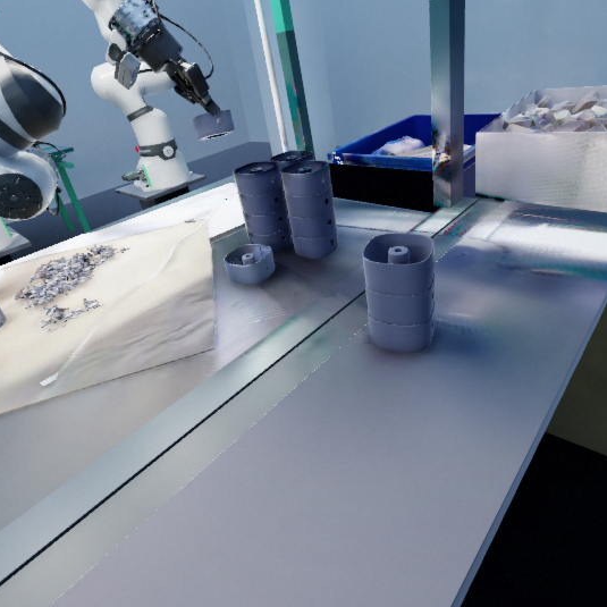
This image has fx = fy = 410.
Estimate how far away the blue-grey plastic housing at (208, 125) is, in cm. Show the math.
Real size ≈ 8.3 cm
Opposite edges: (194, 129), (232, 120)
Apparent size = √((232 - 194)² + (129 - 120)²) = 39 px
Distance from the camera = focal length × real size / apparent size = 410 × 8.3 / 39 = 87.3 cm
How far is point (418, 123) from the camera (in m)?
1.599
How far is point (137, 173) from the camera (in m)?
1.368
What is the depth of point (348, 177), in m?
1.166
